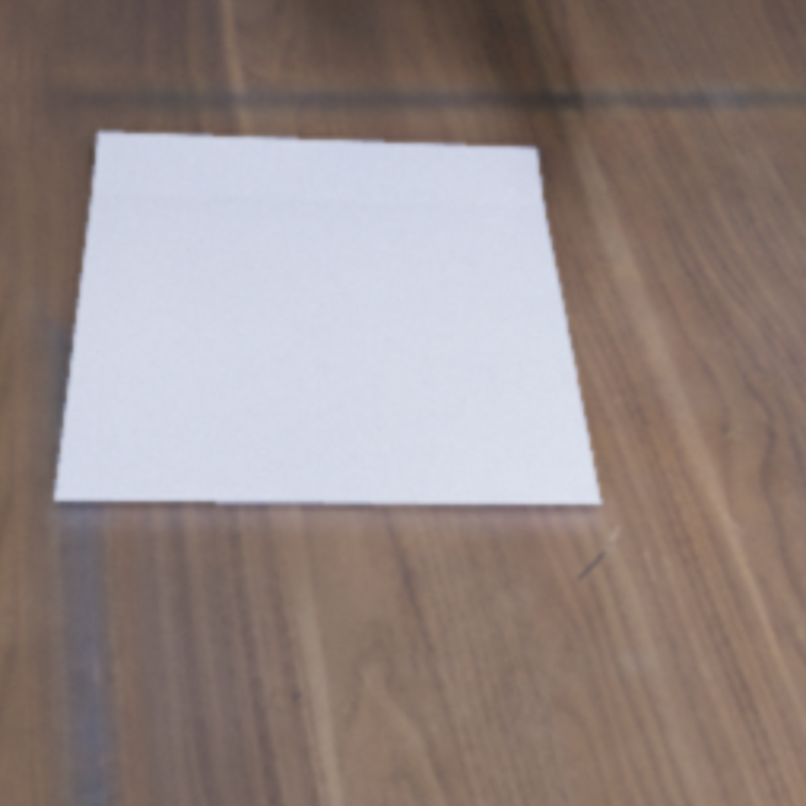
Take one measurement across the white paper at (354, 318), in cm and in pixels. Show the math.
Physical size: about 21.7 cm
Opposite edges: (76, 316), (567, 321)
Size in the image = sqrt((567 - 76)^2 + (321 - 316)^2) = 491 px
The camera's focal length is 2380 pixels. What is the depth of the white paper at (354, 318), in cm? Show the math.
Depth = focal length * physical size / size in the image = 2380 * 21.7 / 491 = 105.2 cm
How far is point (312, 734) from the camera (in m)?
0.843
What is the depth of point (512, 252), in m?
1.134
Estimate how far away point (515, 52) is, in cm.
132.3
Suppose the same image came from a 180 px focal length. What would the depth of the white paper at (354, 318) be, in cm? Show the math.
Depth = focal length * physical size / size in the image = 180 * 21.7 / 491 = 8.0 cm
